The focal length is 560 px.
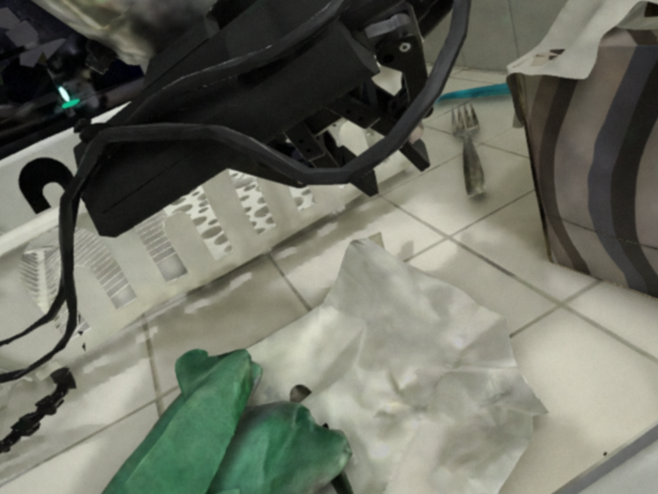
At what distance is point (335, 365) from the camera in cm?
31.3

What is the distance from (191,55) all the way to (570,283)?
233 mm

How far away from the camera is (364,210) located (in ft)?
1.560

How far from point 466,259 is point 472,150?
14.7 cm

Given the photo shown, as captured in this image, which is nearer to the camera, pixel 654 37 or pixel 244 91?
pixel 244 91

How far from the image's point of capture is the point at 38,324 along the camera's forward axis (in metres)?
0.318

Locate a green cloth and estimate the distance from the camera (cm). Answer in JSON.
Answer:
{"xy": [198, 427], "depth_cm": 23.6}

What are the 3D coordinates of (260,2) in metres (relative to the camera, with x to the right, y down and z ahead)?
(-0.022, -0.077, 0.175)

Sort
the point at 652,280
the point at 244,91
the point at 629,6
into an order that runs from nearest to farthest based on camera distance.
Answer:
the point at 244,91 → the point at 629,6 → the point at 652,280

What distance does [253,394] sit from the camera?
1.027 ft

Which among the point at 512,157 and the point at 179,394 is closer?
the point at 179,394

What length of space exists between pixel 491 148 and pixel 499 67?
0.710 feet

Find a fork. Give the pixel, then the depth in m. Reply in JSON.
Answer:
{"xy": [478, 182], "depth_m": 0.441}

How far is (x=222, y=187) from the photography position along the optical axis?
422mm

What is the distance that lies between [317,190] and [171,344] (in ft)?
0.553

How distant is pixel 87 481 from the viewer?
310 mm

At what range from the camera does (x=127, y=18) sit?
0.210 m

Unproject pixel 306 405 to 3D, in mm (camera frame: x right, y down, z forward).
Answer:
(-12, 81, 286)

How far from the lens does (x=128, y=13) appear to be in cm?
20.8
